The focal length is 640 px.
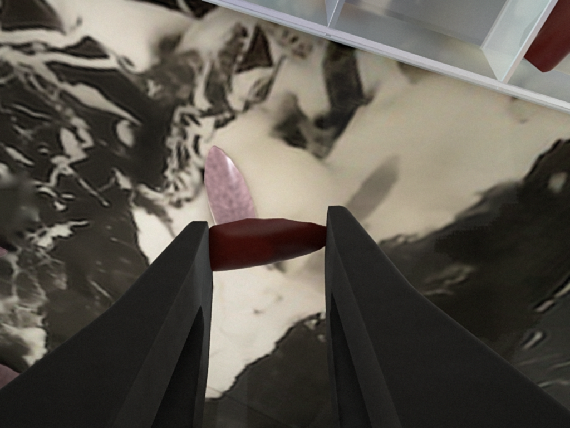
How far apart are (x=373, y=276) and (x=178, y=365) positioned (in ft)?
0.125

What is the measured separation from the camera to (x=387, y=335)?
0.212 ft

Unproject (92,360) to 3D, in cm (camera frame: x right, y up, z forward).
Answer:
(-2.0, -1.5, 6.6)

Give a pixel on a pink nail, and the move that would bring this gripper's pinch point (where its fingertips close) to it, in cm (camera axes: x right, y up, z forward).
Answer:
(228, 180), offset (-1.0, 1.2, 3.2)

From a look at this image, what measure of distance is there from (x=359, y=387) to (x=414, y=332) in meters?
0.033

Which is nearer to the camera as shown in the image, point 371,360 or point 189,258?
point 371,360

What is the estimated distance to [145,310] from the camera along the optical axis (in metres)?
0.076

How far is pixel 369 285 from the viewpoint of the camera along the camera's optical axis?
0.249ft

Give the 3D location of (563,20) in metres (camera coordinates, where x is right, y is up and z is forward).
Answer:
(0.051, 0.035, 0.116)

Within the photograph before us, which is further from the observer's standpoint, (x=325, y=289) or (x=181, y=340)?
(x=325, y=289)

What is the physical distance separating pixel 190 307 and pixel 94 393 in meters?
0.031

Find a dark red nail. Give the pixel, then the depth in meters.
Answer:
(264, 237), 0.108 meters

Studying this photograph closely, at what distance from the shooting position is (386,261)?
8.3 cm

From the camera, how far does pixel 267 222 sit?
10.8 cm

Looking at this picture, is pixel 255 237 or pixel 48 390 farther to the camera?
pixel 255 237

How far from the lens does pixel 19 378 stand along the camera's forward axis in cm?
6.2

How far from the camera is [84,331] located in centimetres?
7.1

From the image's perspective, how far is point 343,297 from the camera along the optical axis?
84 millimetres

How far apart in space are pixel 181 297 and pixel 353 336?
0.023 meters
